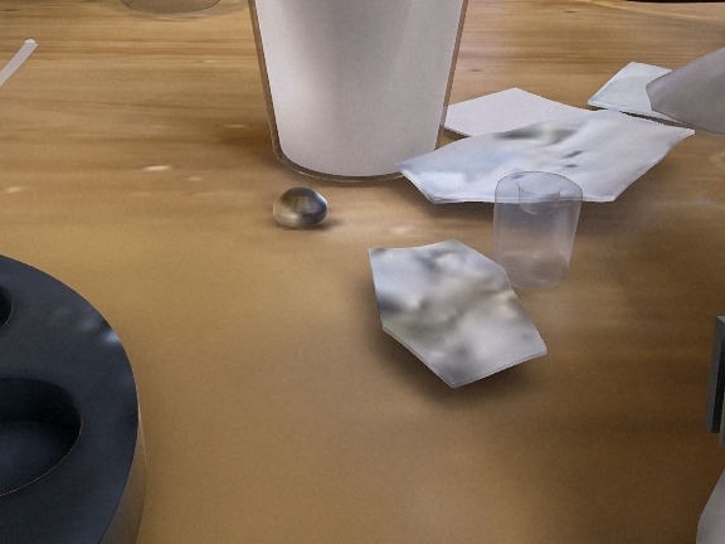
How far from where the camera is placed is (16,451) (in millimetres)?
189

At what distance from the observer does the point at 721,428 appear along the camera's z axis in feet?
0.301

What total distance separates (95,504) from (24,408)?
0.149 ft

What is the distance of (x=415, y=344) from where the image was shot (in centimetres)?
21.6

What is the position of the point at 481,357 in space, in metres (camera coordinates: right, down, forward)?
(0.027, 0.020, 0.211)

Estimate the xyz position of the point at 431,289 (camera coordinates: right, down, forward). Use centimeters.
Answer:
(1.8, 0.4, 23.7)

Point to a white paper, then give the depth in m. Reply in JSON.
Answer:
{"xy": [619, 145], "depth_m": 0.313}

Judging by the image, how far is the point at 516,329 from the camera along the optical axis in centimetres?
21.8

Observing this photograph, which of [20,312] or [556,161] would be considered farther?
[556,161]

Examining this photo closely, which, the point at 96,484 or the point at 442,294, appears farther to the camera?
the point at 442,294

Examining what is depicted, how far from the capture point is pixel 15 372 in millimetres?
193

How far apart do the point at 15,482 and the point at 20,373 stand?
0.023 m

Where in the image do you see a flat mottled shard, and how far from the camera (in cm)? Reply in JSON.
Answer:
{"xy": [466, 301], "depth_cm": 23.2}

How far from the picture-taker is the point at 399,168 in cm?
30.5

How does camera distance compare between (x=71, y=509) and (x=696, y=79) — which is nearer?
(x=71, y=509)

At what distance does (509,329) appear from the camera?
0.219 metres

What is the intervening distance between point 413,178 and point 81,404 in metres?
0.149

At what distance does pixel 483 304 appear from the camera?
23.0 cm

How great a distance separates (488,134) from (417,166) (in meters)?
0.046
